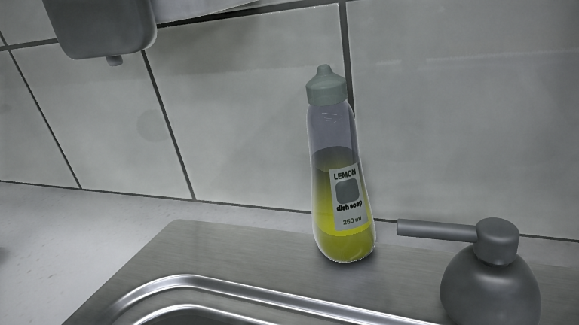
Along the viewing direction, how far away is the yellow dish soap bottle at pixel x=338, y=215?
27.3 centimeters
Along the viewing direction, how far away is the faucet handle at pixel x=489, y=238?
20.8 centimeters
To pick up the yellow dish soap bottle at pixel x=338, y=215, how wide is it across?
4.3 centimeters
